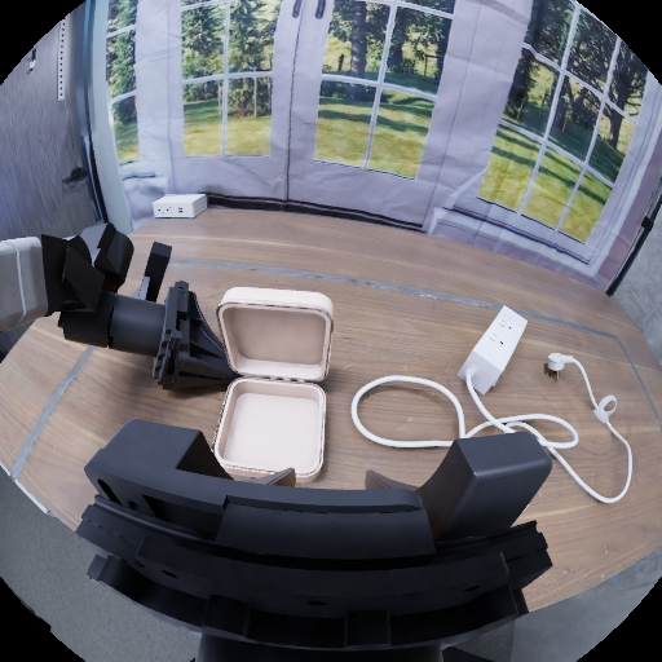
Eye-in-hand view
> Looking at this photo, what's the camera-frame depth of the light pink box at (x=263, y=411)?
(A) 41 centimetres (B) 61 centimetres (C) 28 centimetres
(C)
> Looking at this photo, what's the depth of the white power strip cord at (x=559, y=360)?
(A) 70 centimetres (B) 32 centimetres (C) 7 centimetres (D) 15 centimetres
(B)
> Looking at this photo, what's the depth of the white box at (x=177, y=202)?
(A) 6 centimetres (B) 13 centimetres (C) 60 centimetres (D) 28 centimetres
(C)
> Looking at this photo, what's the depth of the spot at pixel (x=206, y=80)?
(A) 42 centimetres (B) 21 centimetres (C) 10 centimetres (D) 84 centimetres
(A)
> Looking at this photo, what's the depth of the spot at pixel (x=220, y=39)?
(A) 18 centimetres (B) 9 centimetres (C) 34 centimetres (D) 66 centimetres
(C)
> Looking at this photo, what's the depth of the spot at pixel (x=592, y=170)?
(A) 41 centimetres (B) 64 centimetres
(A)
